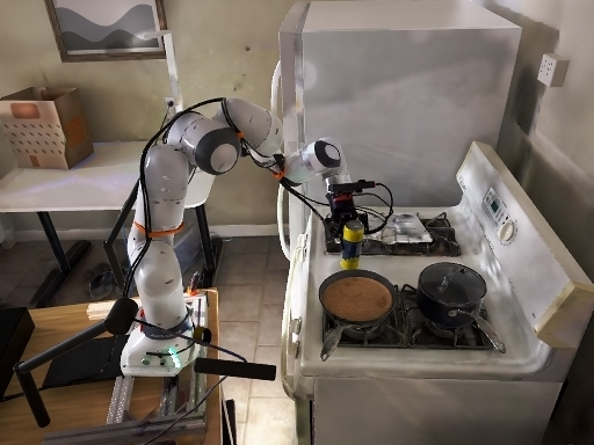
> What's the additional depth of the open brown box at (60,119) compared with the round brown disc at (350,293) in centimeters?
About 115cm.
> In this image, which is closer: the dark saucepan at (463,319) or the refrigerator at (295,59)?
The dark saucepan.
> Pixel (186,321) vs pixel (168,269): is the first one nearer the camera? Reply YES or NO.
NO.
